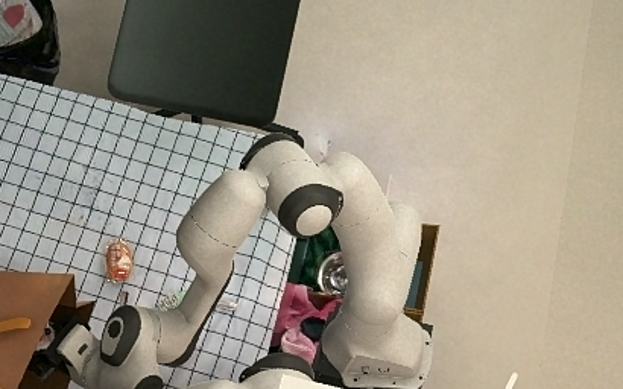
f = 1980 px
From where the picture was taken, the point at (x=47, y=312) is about 3.66 m away.
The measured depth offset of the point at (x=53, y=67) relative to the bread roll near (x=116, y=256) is 0.79 m.
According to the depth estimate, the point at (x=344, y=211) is 3.52 m from the camera.
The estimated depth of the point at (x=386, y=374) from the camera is 3.95 m.
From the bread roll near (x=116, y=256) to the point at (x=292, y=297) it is 0.68 m.
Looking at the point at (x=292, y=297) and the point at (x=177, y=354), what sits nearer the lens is the point at (x=177, y=354).
